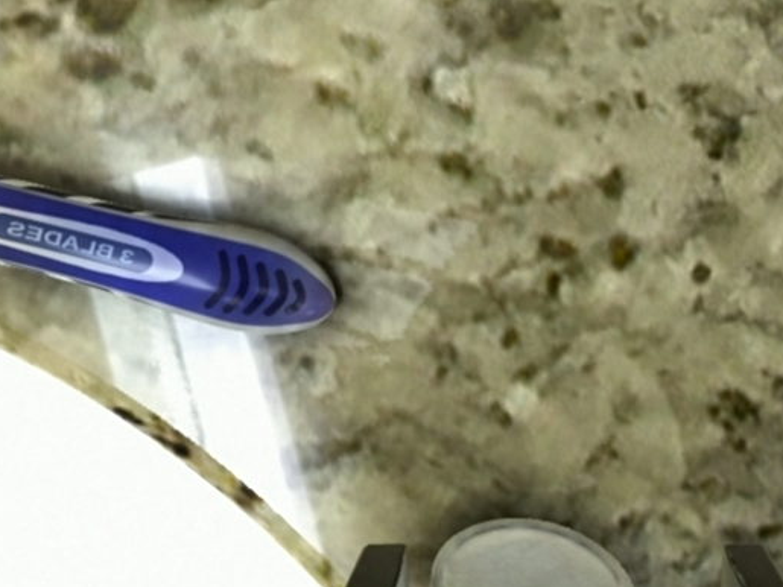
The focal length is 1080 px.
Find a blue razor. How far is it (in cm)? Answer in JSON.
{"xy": [49, 221], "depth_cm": 17.4}
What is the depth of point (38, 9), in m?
0.189
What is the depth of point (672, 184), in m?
0.192
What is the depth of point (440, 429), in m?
0.192
